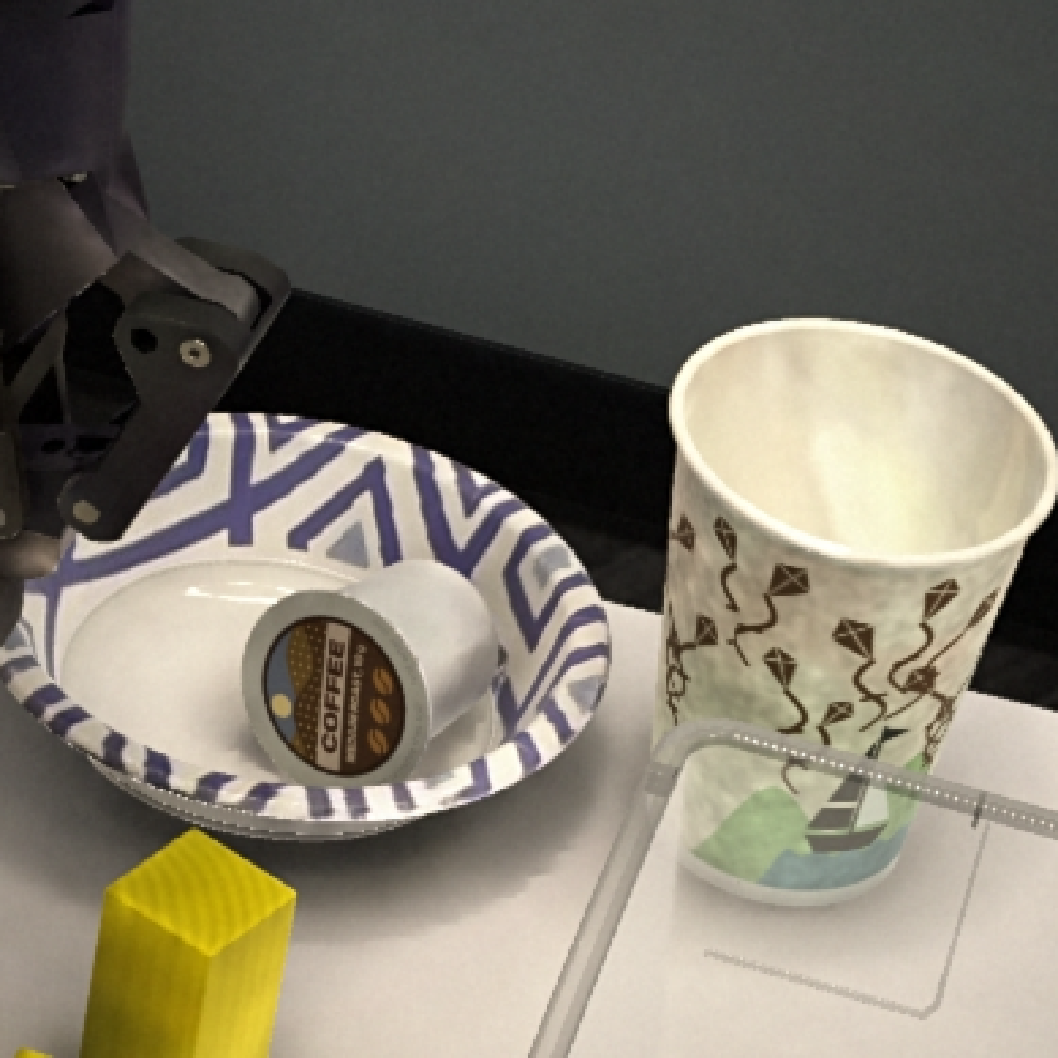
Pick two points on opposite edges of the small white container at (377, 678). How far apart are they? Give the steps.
Physical size: about 6.1 cm
Edge pixels: (247, 716), (497, 644)
Size in the image = sqrt((497 - 247)^2 + (716 - 644)^2) = 260 px
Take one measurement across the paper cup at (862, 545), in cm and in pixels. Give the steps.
Physical size: about 7.9 cm
Edge pixels: (669, 532), (1019, 556)
Size in the image = sqrt((1019 - 669)^2 + (556 - 532)^2) = 351 px
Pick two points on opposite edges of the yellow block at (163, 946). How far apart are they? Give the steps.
Physical size: about 4.0 cm
Edge pixels: (98, 936), (282, 965)
Size in the image = sqrt((282 - 98)^2 + (965 - 936)^2) = 186 px
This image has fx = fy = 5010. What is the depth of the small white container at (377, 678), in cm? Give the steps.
Depth = focal length * physical size / size in the image = 5010 * 6.1 / 260 = 117.5 cm
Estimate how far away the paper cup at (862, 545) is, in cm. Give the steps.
Depth = focal length * physical size / size in the image = 5010 * 7.9 / 351 = 112.8 cm
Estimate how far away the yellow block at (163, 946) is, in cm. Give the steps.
Depth = focal length * physical size / size in the image = 5010 * 4.0 / 186 = 107.7 cm
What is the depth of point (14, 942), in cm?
110.6
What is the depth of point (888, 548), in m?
1.172
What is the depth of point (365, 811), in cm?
110.3
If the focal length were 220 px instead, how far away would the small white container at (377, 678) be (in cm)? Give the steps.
Depth = focal length * physical size / size in the image = 220 * 6.1 / 260 = 5.2 cm
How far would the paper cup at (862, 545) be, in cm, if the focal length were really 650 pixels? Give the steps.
Depth = focal length * physical size / size in the image = 650 * 7.9 / 351 = 14.6 cm
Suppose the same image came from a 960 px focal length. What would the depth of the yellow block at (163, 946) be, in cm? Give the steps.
Depth = focal length * physical size / size in the image = 960 * 4.0 / 186 = 20.6 cm
